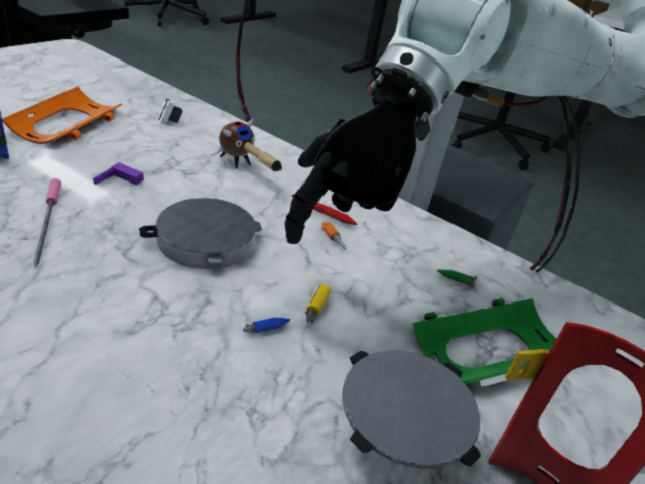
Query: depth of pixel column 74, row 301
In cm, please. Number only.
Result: 62.0
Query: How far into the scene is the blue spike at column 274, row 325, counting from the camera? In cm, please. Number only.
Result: 62.6
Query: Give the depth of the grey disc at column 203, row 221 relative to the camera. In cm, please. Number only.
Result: 73.8
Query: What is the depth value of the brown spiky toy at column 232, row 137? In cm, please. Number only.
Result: 89.4
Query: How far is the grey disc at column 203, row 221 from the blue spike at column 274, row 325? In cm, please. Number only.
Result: 19.8
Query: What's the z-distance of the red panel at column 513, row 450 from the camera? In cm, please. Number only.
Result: 51.5
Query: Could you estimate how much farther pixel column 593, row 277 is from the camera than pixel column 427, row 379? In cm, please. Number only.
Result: 164.0
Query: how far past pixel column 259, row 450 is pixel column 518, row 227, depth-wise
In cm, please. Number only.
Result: 191.1
